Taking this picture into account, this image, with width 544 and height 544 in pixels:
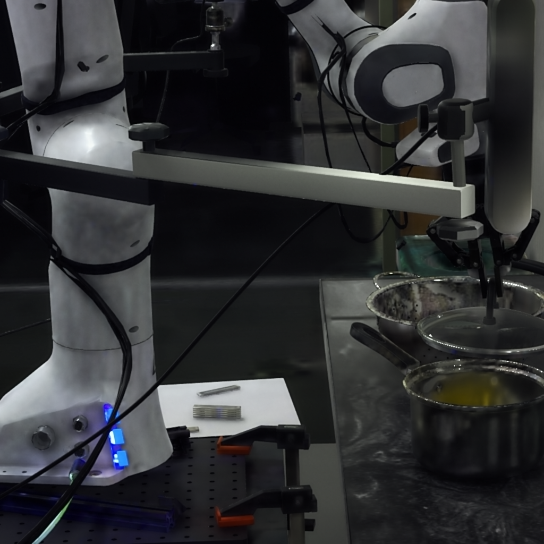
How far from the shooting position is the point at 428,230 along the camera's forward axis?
213.8cm

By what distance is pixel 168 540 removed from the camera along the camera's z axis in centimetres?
193.5

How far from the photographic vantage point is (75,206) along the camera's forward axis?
74.04 inches

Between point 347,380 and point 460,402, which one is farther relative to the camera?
point 347,380

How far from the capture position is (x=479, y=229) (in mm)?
1312

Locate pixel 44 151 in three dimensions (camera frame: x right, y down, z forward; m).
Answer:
(-0.242, -0.128, 1.971)

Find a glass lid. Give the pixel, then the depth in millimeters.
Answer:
(483, 336), 2115 millimeters

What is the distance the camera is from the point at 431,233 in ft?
7.016

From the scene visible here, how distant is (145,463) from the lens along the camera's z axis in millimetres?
2024

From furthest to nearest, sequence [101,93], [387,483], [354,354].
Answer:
[354,354], [387,483], [101,93]

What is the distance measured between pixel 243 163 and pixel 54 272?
614mm

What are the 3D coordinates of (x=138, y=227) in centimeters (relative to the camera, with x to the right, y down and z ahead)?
(-13.9, -4.7, 192.5)

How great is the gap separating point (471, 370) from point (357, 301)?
0.627m

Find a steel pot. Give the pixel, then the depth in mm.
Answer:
(504, 438), 2134 mm

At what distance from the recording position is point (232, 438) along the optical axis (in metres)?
2.176

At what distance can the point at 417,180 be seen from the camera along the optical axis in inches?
52.53

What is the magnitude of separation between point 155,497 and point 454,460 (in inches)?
13.97

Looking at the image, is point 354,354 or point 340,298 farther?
point 340,298

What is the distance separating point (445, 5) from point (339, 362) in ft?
2.360
